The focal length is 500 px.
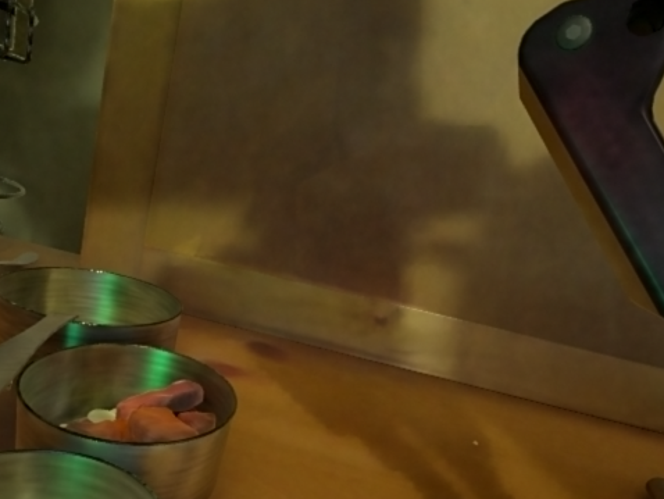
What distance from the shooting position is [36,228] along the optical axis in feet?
1.450

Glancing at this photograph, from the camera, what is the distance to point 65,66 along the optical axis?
425 mm

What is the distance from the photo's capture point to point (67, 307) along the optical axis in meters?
0.254

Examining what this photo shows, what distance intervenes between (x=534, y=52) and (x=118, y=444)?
126mm

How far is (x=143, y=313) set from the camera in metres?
0.263

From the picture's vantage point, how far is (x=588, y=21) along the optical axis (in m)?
0.094

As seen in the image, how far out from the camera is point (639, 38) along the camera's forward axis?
92 mm

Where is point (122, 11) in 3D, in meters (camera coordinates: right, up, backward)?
(-0.138, 0.146, -0.331)

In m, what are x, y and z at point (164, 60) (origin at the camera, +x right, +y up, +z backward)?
(-0.112, 0.116, -0.333)

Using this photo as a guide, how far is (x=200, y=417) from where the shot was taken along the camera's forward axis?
159 millimetres

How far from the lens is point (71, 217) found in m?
0.441

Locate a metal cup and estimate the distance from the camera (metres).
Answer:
(79, 302), 0.258 metres
